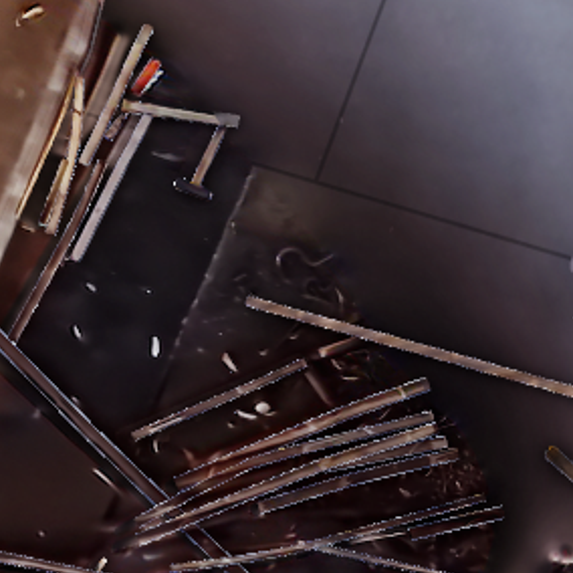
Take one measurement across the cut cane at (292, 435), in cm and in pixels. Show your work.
Physical size ≈ 52.5 cm
Edge pixels: (175, 483), (427, 381)
Apparent size = √((427 − 175)² + (483 − 381)²) = 272 px
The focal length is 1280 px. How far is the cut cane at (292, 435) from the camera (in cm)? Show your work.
Distance from the camera = focal length × physical size / apparent size = 1280 × 52.5 / 272 = 247.1 cm
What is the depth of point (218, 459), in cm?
247.7
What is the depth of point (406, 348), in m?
2.524
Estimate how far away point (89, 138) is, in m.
2.684
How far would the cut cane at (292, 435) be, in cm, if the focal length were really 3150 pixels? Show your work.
Distance from the camera = focal length × physical size / apparent size = 3150 × 52.5 / 272 = 608.0 cm
